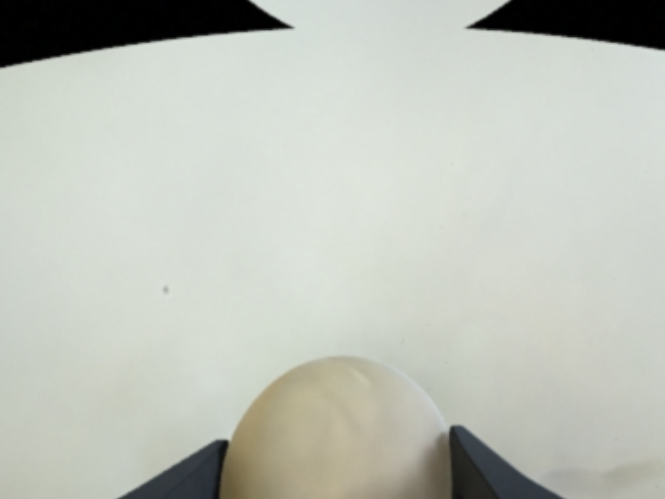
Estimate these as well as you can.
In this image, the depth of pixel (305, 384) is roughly 11.4 centimeters.
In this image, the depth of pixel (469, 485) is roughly 9.3 centimeters.
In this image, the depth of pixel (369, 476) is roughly 10.2 centimeters.
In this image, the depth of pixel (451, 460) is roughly 11.4 centimeters.
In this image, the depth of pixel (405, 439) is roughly 10.8 centimeters.
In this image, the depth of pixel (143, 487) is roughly 9.3 centimeters.
